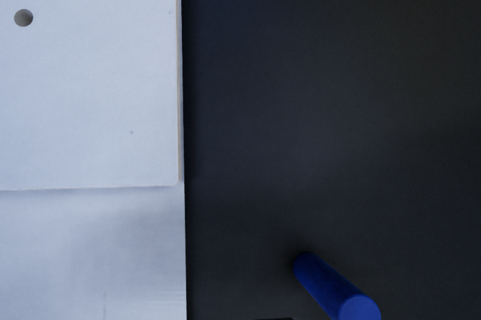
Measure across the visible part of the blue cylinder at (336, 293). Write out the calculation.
True span ≈ 1.6 cm
Endpoints: (321, 307), (351, 282)
Apparent span = √((351 − 321)² + (307 − 282)²) = 39 px
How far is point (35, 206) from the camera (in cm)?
15.3
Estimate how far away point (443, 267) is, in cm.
16.4
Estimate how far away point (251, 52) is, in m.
0.174
